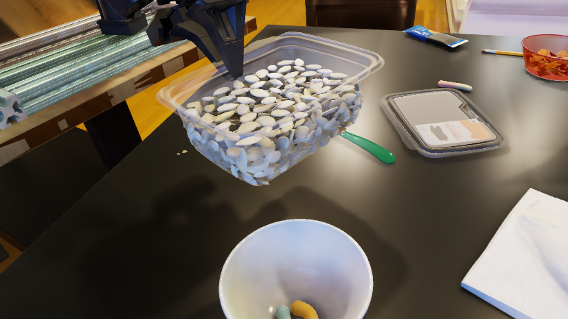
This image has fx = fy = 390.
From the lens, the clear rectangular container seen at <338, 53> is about 38.8 centimeters away.
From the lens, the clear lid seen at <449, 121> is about 53.6 centimeters away.
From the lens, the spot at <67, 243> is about 41.5 centimeters away.
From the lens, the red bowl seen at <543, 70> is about 62.7 centimeters away.
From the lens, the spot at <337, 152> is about 51.2 centimeters away.
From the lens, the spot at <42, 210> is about 117.1 centimeters away.
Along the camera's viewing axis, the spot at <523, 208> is 39.4 centimeters out.
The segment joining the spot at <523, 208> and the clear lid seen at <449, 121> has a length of 17.8 centimeters.
